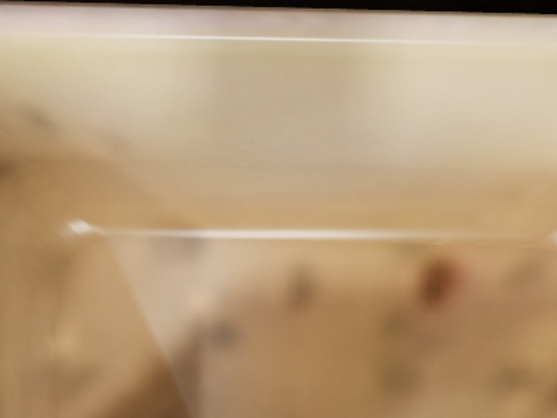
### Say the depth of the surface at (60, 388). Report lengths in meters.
Close to 0.127 m.

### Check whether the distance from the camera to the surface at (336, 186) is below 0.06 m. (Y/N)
N

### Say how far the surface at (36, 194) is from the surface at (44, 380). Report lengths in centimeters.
Roughly 1.7 cm.

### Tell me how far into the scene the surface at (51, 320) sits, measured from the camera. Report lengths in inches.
I'd estimate 5.0 in.

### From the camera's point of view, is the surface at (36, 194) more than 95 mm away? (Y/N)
Y

